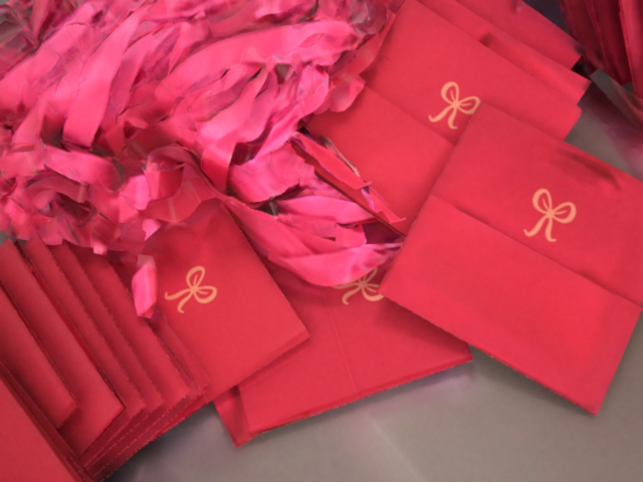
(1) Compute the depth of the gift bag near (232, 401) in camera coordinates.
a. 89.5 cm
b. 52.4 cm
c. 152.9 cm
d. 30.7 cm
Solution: d
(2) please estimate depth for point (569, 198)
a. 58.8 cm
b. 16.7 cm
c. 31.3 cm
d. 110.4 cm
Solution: c
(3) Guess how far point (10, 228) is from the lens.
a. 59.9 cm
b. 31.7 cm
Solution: b
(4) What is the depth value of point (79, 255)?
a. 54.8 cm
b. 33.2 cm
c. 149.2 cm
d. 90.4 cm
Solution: b
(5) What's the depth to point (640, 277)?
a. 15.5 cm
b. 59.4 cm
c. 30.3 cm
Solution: c
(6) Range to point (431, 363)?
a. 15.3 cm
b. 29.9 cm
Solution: b
